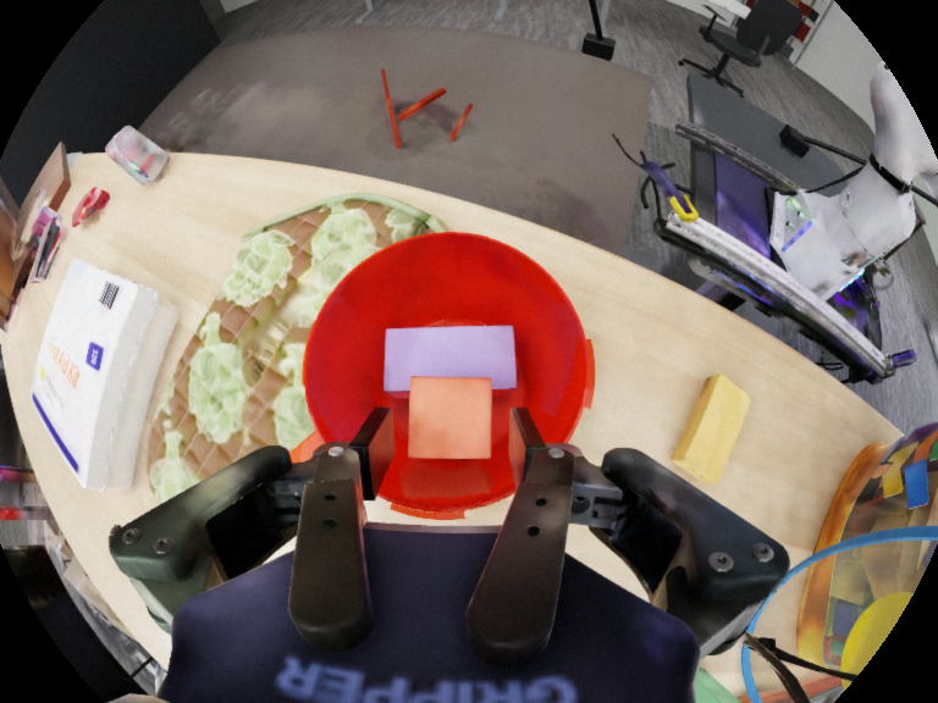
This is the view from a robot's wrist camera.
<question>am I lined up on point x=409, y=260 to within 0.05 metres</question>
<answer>Nope.</answer>
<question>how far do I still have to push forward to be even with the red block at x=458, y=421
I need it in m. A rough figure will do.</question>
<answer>Estimated 0.01 metres.</answer>
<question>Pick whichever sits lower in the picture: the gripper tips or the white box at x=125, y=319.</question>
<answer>In the picture, the gripper tips appear lower than the white box at x=125, y=319.</answer>
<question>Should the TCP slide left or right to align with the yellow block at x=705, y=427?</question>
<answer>I'd say right.</answer>
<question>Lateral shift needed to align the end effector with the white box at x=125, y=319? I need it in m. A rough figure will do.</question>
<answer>That's 0.29 metres left.</answer>
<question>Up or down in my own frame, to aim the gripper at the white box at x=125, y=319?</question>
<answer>You'd move up.</answer>
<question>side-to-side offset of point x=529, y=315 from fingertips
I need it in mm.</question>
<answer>Just about 43 millimetres right.</answer>
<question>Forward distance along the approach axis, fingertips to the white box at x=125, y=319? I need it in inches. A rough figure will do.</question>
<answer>3 inches more.</answer>
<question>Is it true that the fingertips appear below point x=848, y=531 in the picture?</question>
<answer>Nope.</answer>
